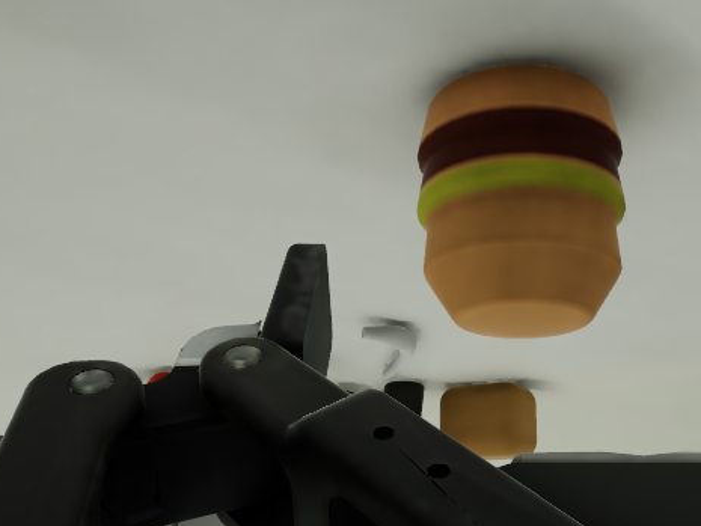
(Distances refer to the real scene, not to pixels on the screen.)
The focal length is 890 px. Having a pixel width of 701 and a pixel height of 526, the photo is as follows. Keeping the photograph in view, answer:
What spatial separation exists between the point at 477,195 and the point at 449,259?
17mm

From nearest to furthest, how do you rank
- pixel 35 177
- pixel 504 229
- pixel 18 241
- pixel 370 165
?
1. pixel 504 229
2. pixel 370 165
3. pixel 35 177
4. pixel 18 241

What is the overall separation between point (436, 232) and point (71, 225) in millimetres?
172

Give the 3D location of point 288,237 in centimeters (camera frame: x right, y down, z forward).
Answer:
(-2.3, -0.9, 34.0)

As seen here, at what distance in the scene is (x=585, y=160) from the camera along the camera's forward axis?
0.681 feet

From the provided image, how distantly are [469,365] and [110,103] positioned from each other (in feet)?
1.11

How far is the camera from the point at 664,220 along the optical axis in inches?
12.10

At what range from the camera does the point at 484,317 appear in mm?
213

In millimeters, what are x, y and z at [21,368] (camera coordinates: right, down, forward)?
(-206, 67, 587)

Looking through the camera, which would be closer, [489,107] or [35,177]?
[489,107]

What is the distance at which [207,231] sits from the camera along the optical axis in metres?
0.34

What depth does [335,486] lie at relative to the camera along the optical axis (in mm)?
96

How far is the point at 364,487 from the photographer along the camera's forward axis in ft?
0.30

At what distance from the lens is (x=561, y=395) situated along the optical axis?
0.62 metres

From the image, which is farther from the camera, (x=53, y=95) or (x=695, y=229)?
(x=695, y=229)

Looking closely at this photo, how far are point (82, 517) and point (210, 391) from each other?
2.7cm

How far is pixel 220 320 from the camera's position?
0.46 metres
